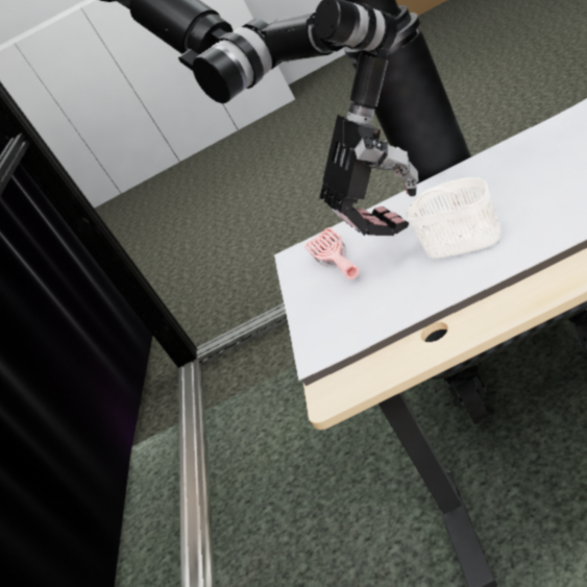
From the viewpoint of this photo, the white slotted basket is four feet away.
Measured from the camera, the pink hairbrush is five feet away.
